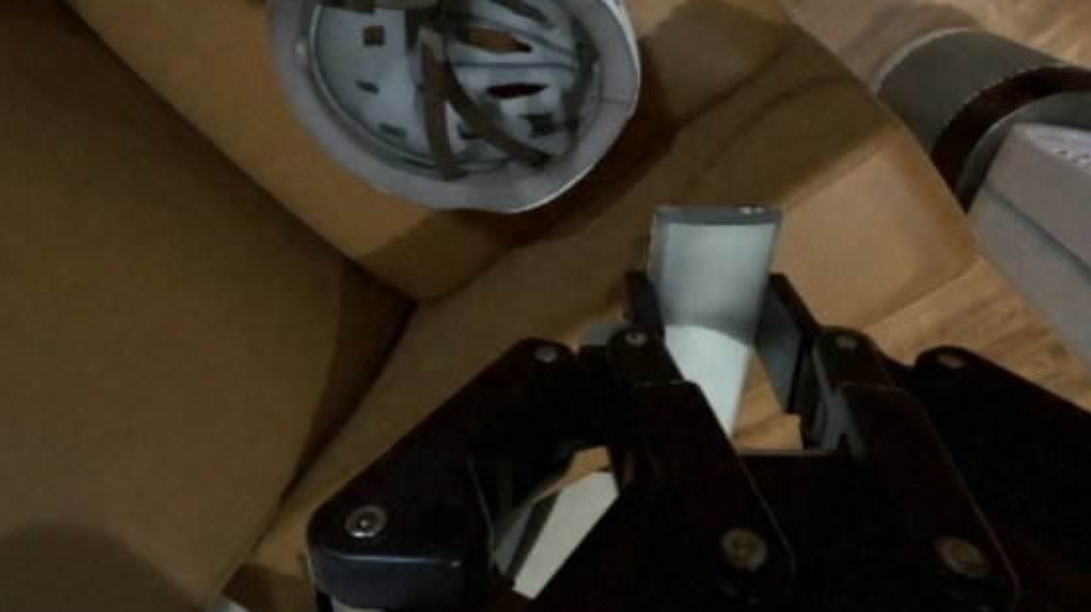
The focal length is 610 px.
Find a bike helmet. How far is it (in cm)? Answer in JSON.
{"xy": [415, 148], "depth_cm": 47.8}
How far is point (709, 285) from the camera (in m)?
0.154
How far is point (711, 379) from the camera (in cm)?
17.2
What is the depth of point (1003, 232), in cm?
55.7
